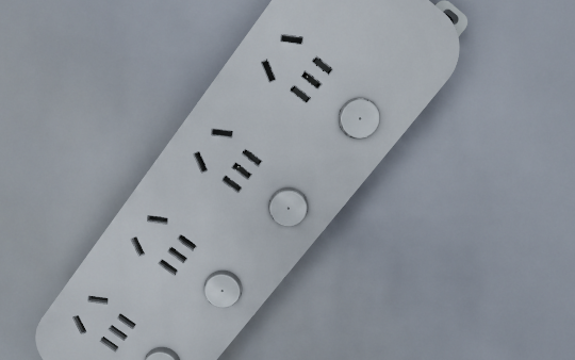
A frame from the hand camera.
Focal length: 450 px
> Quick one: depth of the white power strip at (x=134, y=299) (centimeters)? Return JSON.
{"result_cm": 17.9}
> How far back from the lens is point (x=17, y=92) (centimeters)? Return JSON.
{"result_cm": 19.5}
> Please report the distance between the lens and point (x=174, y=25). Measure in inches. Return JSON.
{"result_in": 7.4}
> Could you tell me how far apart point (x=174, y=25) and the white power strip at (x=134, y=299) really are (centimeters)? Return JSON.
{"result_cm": 11.4}
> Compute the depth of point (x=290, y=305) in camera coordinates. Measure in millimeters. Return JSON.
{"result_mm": 212}
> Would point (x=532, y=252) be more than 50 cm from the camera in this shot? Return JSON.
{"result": false}
